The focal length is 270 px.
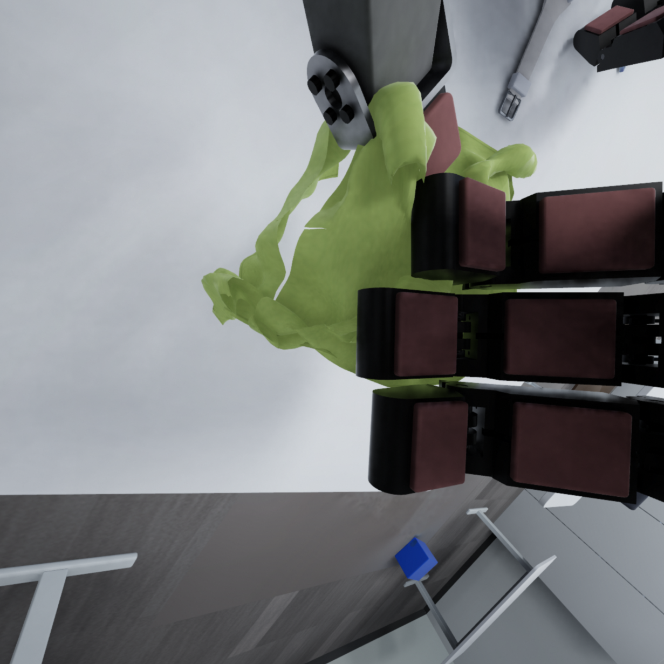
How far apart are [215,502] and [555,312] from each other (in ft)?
5.66

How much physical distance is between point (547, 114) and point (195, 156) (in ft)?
1.09

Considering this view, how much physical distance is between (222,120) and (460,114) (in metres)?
0.19

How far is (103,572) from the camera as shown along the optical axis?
4.188 ft

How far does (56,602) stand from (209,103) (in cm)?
177.5

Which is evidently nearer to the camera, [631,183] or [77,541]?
[631,183]

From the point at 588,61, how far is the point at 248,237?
0.33m

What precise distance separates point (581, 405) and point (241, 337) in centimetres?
21.5

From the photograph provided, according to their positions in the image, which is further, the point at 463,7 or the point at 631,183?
the point at 631,183

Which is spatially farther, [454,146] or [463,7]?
[463,7]

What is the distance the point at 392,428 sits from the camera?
7.4 cm

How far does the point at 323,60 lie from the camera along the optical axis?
67mm

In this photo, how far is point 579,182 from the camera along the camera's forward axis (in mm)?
341

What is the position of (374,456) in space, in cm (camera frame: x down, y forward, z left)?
(3.5, 7.8, -1.2)

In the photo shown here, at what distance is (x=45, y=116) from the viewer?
13.5 cm

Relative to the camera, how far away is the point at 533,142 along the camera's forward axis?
0.919ft

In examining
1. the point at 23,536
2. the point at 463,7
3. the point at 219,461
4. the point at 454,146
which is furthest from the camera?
the point at 23,536

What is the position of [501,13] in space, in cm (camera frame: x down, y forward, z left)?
(-24.2, 21.0, -12.9)

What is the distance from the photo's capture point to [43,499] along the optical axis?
998 mm

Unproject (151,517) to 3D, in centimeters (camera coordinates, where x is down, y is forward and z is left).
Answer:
(86.1, 125.9, 83.6)

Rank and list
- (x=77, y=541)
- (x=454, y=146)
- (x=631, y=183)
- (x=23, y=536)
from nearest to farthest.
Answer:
1. (x=454, y=146)
2. (x=631, y=183)
3. (x=23, y=536)
4. (x=77, y=541)

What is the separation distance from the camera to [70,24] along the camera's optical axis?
0.415 ft

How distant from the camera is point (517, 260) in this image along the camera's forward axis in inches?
3.68
